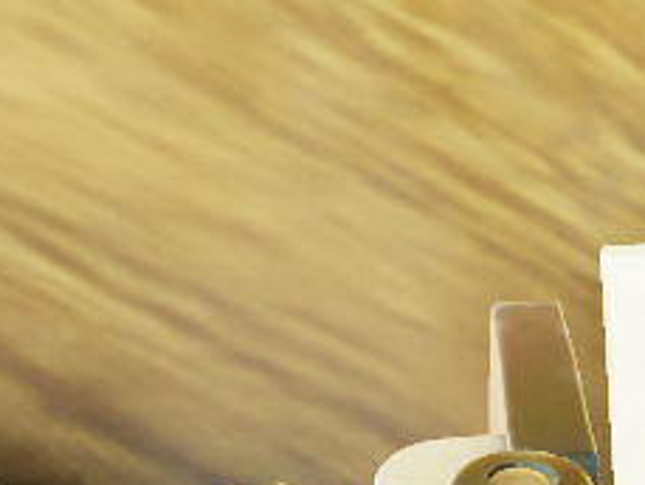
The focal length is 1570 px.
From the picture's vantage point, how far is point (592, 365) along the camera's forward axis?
18.8 cm

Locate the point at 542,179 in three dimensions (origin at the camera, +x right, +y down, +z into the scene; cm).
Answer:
(2.4, -0.7, 17.4)

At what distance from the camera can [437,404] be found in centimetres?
19.2

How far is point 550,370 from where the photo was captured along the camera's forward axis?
0.483 feet

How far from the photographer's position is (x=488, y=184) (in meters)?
0.174

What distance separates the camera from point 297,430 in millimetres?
194

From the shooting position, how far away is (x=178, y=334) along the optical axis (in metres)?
0.186

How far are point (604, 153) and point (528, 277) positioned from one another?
0.060 feet

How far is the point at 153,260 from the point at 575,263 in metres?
0.049

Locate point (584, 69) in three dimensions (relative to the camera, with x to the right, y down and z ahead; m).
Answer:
(0.028, -0.018, 0.166)

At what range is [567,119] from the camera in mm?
169

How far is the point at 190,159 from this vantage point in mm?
173

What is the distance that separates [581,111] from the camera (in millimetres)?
169

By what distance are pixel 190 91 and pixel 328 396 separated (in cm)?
4.4

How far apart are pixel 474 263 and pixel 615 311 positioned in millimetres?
17

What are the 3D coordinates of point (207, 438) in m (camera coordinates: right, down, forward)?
(-0.014, 0.024, 0.195)
